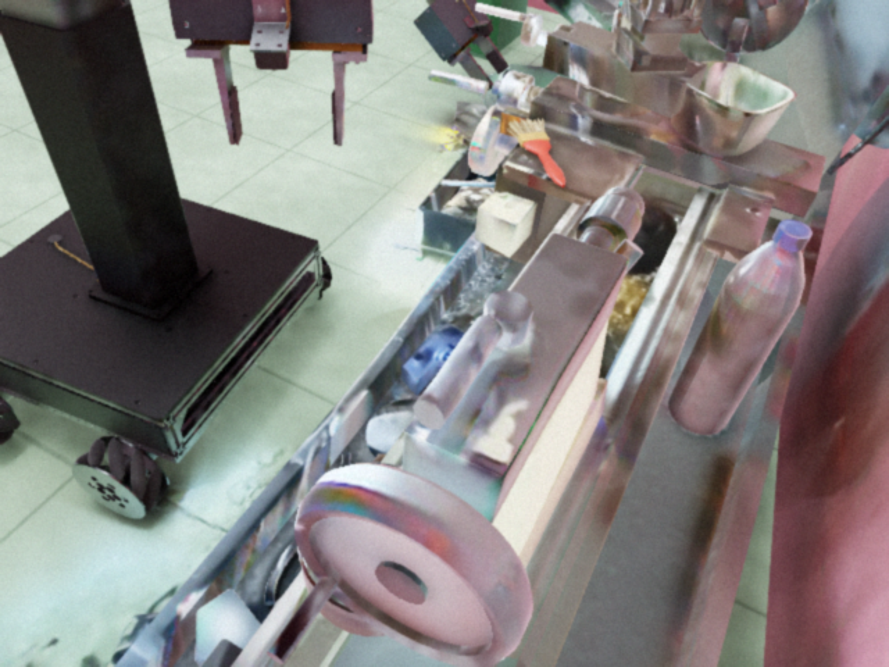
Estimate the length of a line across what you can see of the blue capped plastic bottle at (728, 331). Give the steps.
True size ≈ 7.6 cm
Edge pixels: (707, 318), (769, 355)
Size in pixels = √((769 - 707)² + (355 - 318)²) = 72 px
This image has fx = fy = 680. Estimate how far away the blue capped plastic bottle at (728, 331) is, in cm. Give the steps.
Depth = focal length · true size / size in pixels = 680 · 7.6 / 72 = 71.8 cm
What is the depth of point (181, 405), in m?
1.19
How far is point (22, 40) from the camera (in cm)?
96.9
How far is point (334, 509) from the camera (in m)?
0.30
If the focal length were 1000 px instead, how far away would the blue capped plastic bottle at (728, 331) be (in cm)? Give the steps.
Depth = focal length · true size / size in pixels = 1000 · 7.6 / 72 = 105.6 cm
